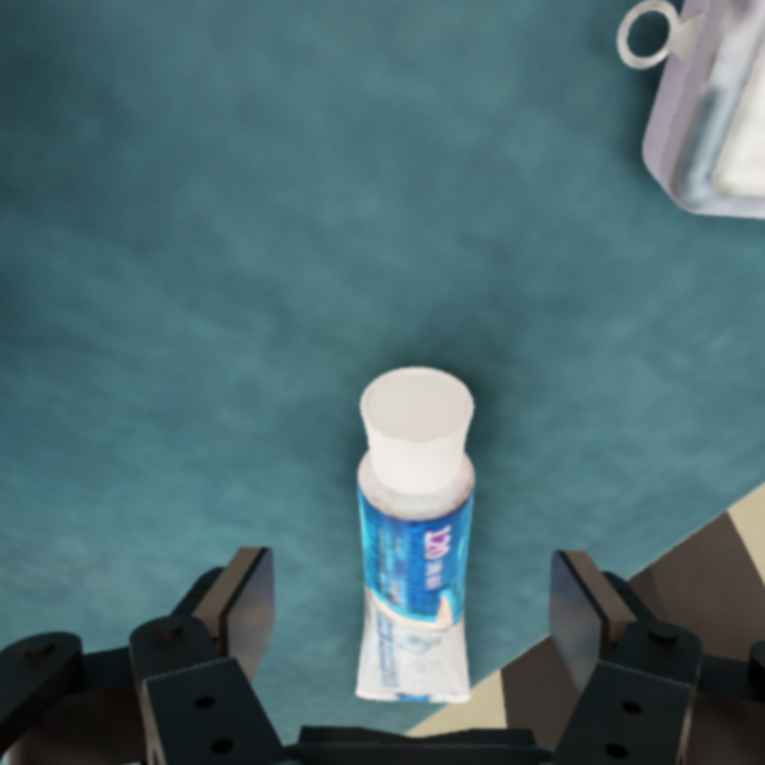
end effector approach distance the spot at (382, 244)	3 centimeters
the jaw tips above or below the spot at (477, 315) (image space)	below
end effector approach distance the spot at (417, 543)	4 centimeters
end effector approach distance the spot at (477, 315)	4 centimeters
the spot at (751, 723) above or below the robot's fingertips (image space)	below
